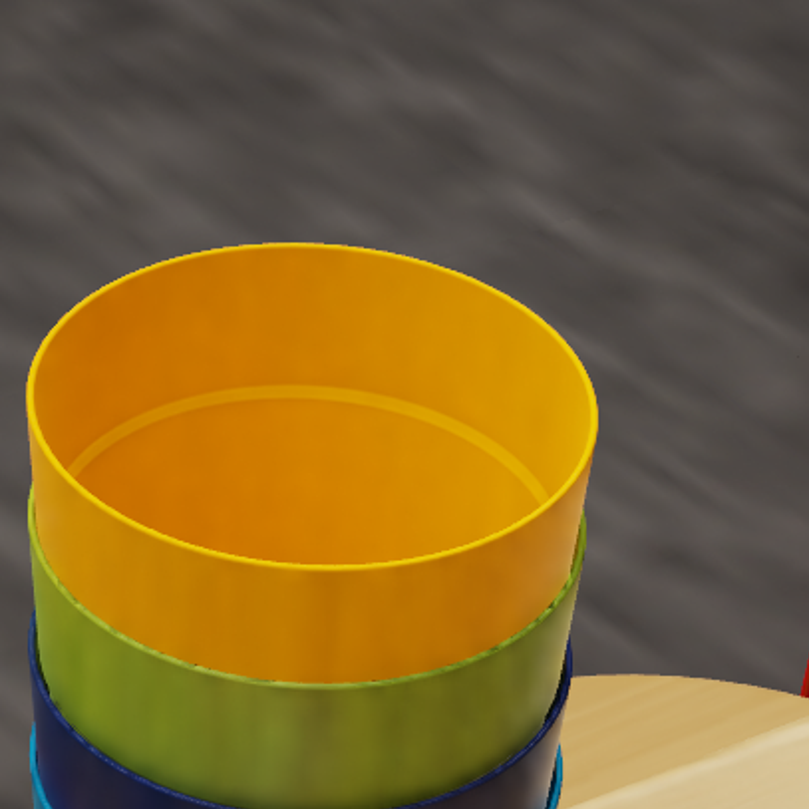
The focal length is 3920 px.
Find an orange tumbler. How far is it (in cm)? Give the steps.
Pixel: (167, 408)
Edge pixels: (31, 463), (591, 463)
Span in the image = 591 - 31 = 560 px
True span ≈ 9.7 cm
Depth = focal length · true span / span in the image = 3920 · 9.7 / 560 = 67.9 cm
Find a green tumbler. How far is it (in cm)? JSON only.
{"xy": [179, 706], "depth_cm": 63.6}
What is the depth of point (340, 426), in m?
0.705
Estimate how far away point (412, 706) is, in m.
0.636
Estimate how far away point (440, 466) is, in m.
0.702
